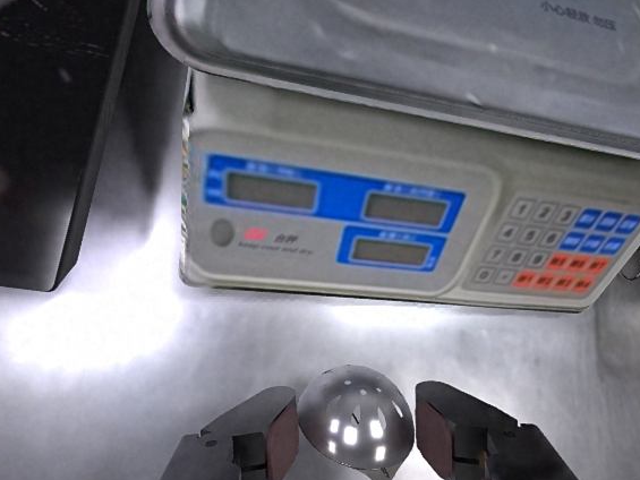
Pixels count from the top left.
Can you tell if pixel (143,182) is closer to the camera than pixel (316,140)? True or false?
=> false
From the camera's point of view, which is nearer: pixel (546,337) or pixel (28,428)?
=> pixel (28,428)
camera to pixel (402,271) distance pls
Give it in cm.
=> 25
Roughly how far is pixel (143,182) from pixel (451,403) in the actual scene in cm?
=> 25
What's the depth of pixel (622,296) in this frame in cm?
=> 34
